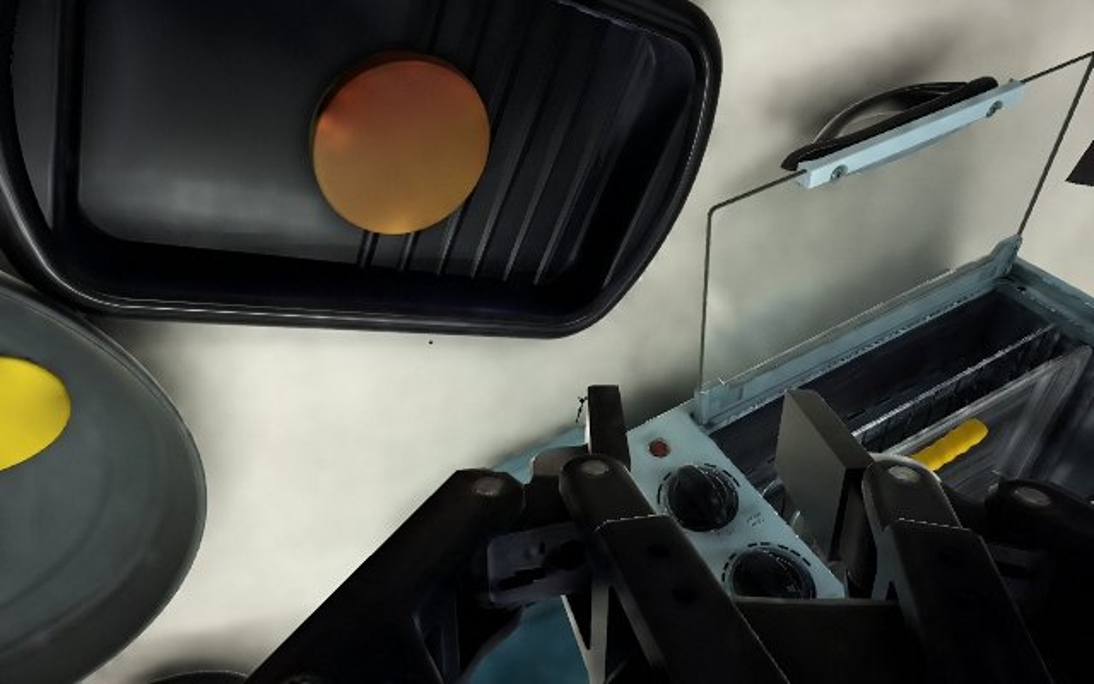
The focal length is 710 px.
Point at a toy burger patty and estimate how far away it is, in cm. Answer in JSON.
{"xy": [426, 147], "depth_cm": 26.8}
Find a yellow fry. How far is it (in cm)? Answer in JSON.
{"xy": [954, 440], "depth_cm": 42.1}
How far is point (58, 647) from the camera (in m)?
0.316
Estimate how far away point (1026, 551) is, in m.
0.113
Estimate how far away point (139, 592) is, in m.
0.313
